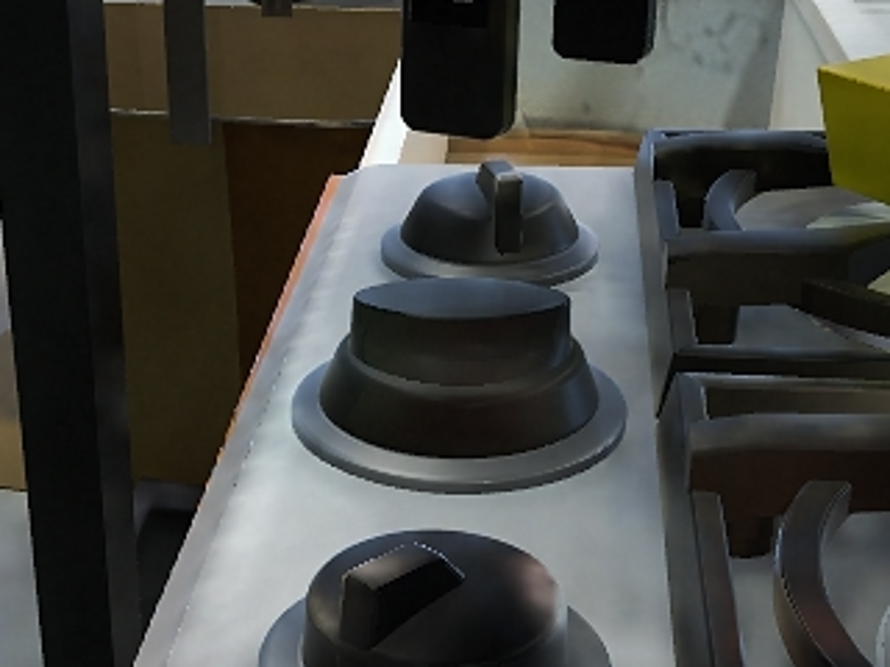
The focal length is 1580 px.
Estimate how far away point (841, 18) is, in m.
0.602
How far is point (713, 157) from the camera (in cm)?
35.4
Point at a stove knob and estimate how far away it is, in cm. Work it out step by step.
Location: (485, 371)
Edge pixels: (328, 368), (588, 368)
Span in the image = 588 - 328 = 260 px
True span ≈ 4.5 cm
Depth = focal length × true span / span in the image = 1580 × 4.5 / 260 = 27.3 cm
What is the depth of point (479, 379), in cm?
26.7
